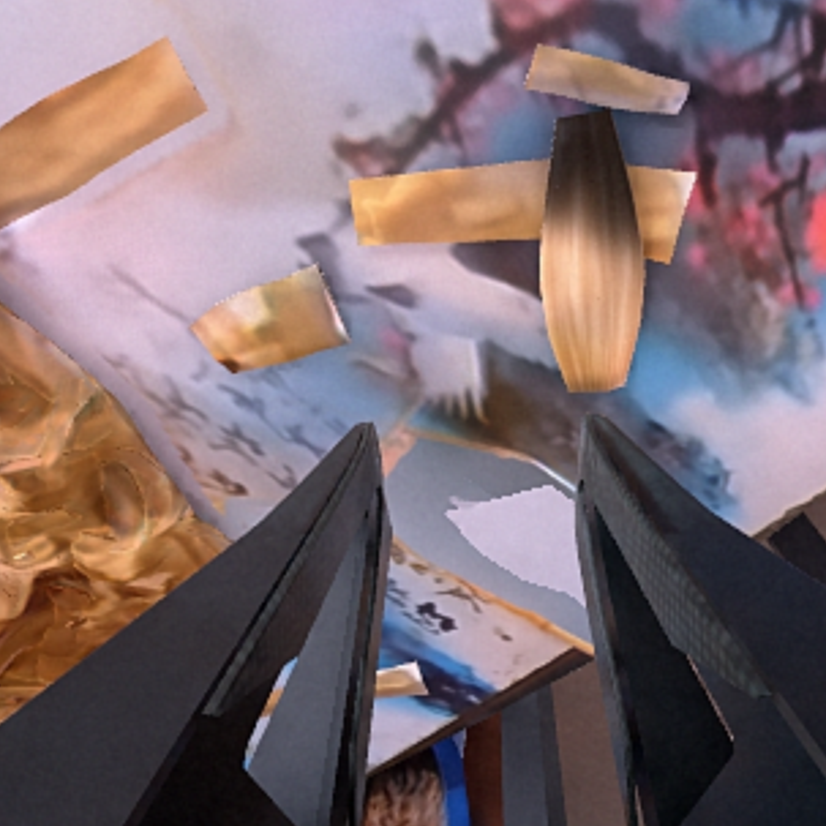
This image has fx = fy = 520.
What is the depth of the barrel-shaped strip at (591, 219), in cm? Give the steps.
Actual span ≈ 9.1 cm
Edges: (591, 112), (591, 391)
Apparent span = 391 - 112 = 279 px
Depth = focal length · actual span / apparent span = 520 · 9.1 / 279 = 17.0 cm
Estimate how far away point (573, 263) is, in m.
0.164
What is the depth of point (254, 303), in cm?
17.7
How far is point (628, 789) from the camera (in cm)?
7.4
